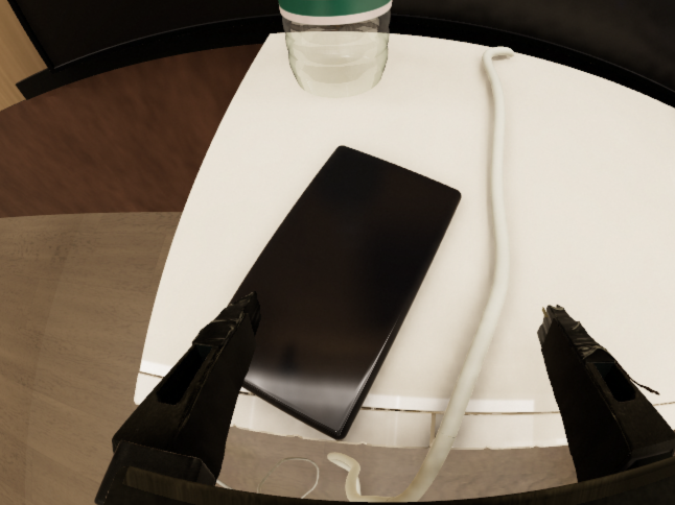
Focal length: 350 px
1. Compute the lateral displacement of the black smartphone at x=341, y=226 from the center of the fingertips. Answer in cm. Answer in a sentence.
The arm's lateral step to align the jaws with the black smartphone at x=341, y=226 is 2.6 cm left.
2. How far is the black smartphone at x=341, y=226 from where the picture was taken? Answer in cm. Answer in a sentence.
Measured from the camera, the black smartphone at x=341, y=226 is 16.8 cm away.
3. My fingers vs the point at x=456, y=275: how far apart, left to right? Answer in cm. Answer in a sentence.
Taken left-right from the claw, the point at x=456, y=275 is located 3.0 cm right.
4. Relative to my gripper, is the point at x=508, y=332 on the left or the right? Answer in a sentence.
From the hand's current position, the point at x=508, y=332 is to the right.
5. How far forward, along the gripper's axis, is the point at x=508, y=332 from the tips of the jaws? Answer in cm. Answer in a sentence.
Along the tool axis, the point at x=508, y=332 sits beyond the tool tip by 2.3 cm.
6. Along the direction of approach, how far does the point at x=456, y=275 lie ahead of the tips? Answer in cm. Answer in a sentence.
The approach-axis offset between the TCP and the point at x=456, y=275 is 4.6 cm.
